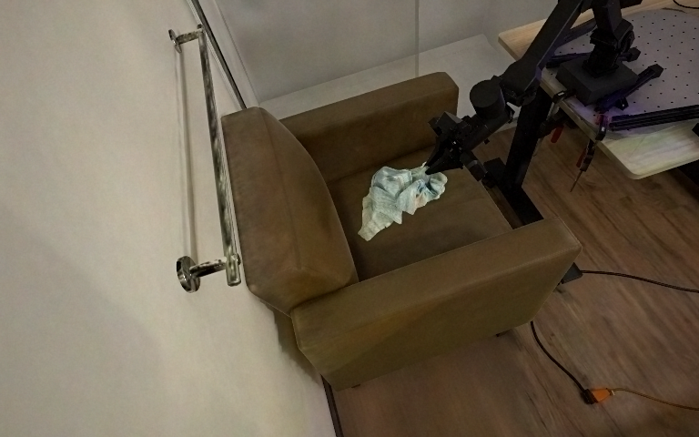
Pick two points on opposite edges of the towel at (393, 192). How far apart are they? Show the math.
True span ≈ 10.7 cm
Edges: (378, 170), (406, 212)
Span in the image = √((406 - 378)² + (212 - 170)²) = 50 px
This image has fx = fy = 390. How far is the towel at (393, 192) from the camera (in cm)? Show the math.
Distance from the camera = focal length × true span / span in the image = 390 × 10.7 / 50 = 83.5 cm
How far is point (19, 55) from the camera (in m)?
0.32
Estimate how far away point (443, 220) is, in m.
1.24
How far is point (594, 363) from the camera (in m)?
1.39
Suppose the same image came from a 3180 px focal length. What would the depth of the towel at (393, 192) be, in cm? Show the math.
Distance from the camera = focal length × true span / span in the image = 3180 × 10.7 / 50 = 680.5 cm
